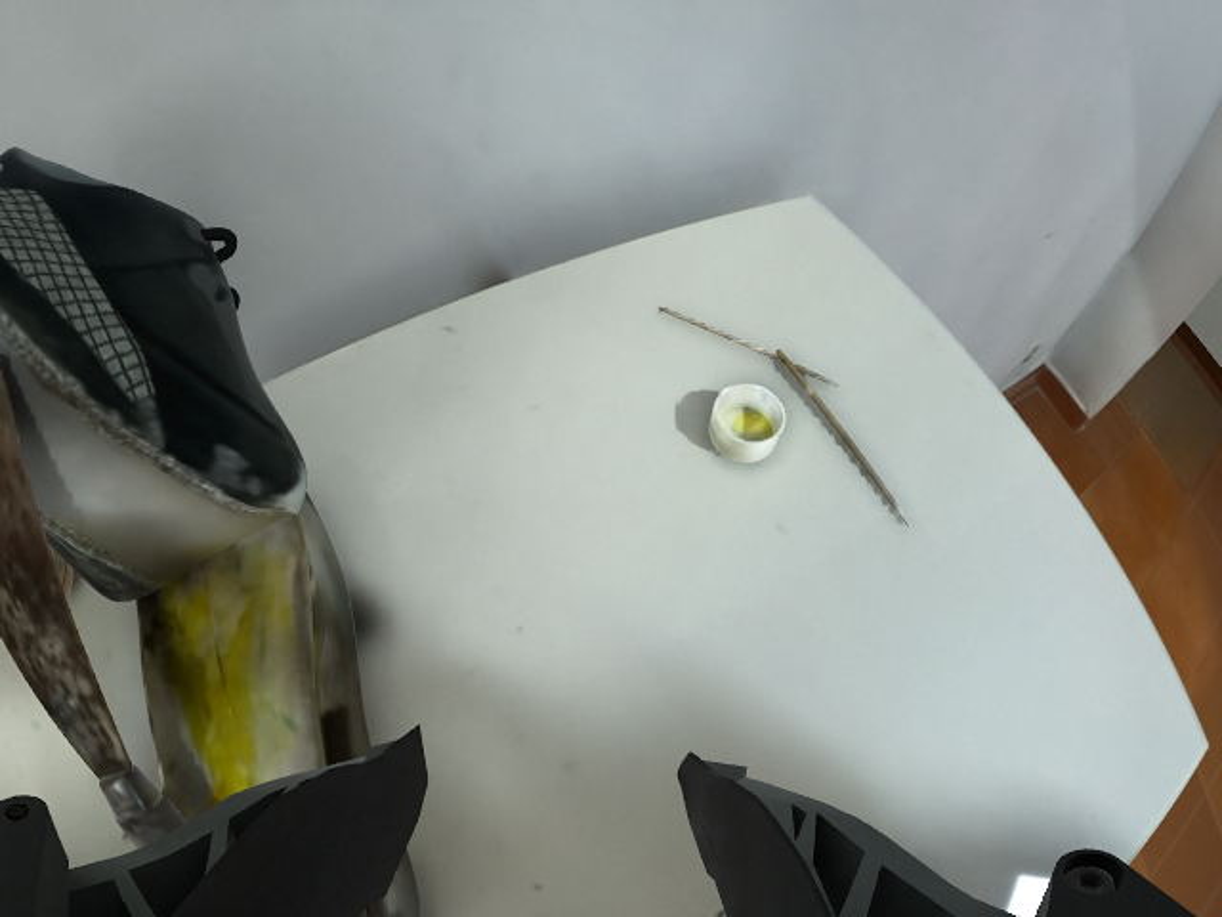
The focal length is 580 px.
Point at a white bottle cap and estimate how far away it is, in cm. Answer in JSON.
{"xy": [743, 421], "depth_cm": 25.3}
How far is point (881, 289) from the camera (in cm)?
30.0
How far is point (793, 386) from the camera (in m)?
0.265
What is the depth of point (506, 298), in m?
0.294
